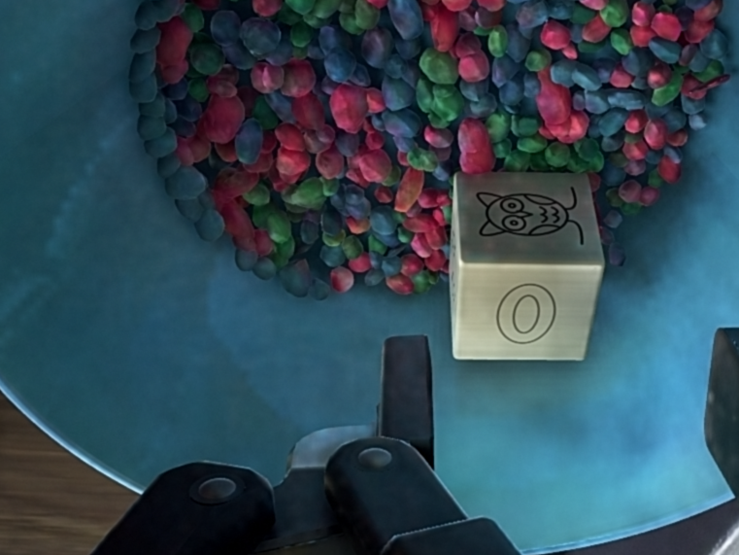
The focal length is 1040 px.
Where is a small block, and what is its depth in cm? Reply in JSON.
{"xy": [545, 260], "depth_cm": 20.9}
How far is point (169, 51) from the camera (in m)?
0.199
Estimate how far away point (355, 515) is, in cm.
11.3
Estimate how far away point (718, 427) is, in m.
0.168
